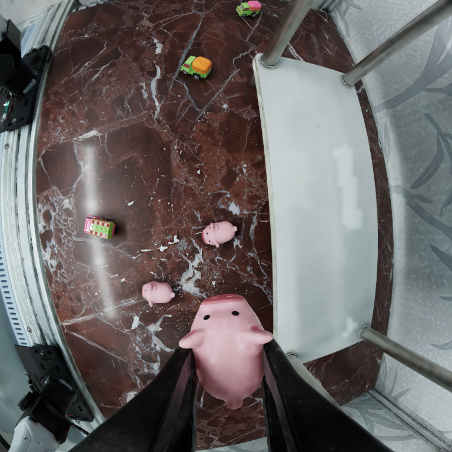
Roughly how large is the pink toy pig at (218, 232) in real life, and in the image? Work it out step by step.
Real size ≈ 4.7 cm
Edges: (204, 241), (232, 224)
Apparent size = √((232 − 204)² + (241 − 224)²) = 33 px
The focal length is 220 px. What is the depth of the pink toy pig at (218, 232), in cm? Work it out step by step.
Distance from the camera = focal length × real size ÷ apparent size = 220 × 4.7 ÷ 33 = 31.3 cm
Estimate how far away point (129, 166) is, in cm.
30.5
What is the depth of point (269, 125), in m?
0.274
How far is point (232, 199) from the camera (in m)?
0.334
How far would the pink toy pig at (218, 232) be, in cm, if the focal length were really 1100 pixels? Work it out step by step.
Distance from the camera = focal length × real size ÷ apparent size = 1100 × 4.7 ÷ 33 = 156.7 cm
